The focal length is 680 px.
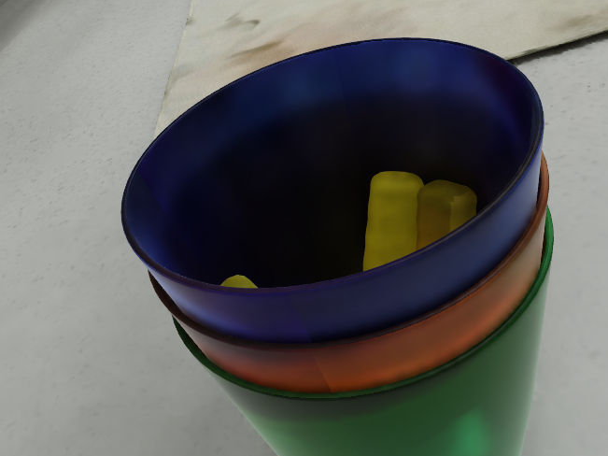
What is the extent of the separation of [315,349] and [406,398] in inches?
0.77

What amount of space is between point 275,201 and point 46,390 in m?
0.138

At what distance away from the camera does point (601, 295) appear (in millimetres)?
220

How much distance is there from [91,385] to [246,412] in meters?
0.133

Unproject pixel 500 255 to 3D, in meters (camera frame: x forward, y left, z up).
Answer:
(0.109, -0.030, -0.004)

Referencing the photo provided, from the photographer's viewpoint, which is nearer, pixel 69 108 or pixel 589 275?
pixel 589 275

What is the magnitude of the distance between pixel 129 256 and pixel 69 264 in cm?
3.1

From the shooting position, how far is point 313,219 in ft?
0.581

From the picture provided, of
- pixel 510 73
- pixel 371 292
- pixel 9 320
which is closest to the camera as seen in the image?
pixel 371 292

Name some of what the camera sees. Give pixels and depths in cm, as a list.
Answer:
- green cup (457,448): 13.2 cm

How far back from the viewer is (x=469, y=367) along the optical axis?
0.114 meters

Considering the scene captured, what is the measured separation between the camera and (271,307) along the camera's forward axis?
101 millimetres

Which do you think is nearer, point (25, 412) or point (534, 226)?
point (534, 226)

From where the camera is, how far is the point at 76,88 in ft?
1.564

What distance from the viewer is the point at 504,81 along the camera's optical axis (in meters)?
0.131

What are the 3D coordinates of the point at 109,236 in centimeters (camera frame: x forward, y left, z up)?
(31.8, 9.2, -0.4)

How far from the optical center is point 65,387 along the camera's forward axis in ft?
0.819

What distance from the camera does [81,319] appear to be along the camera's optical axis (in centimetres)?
27.7
